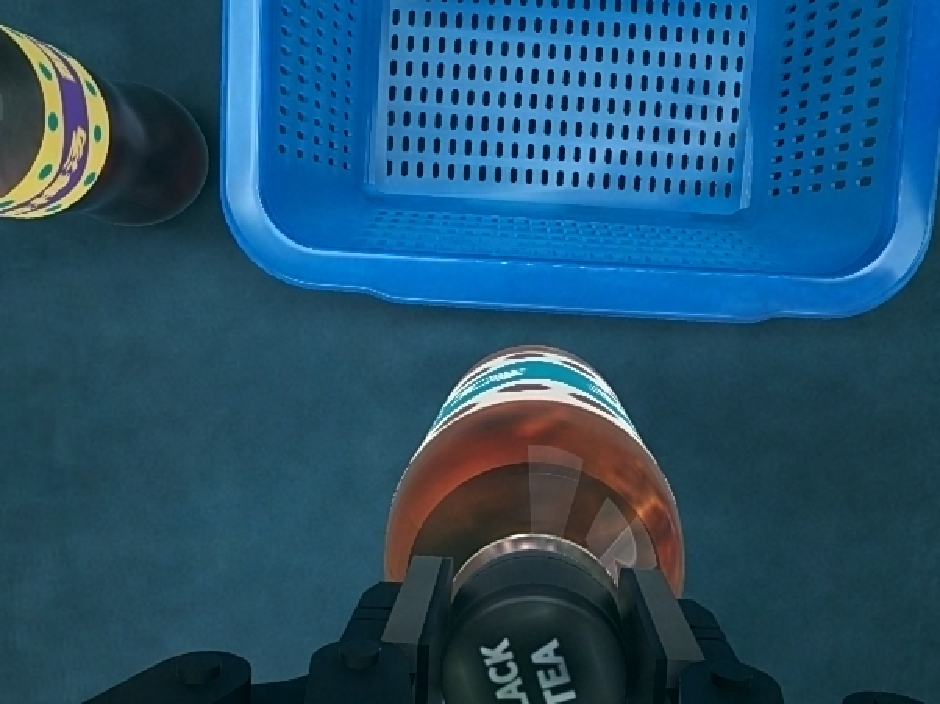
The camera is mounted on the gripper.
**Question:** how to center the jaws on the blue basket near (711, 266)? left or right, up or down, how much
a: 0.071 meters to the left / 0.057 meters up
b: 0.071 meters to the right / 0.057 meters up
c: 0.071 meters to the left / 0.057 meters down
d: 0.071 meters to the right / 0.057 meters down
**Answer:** b

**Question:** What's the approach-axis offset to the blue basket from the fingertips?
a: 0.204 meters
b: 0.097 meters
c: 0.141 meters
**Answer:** a

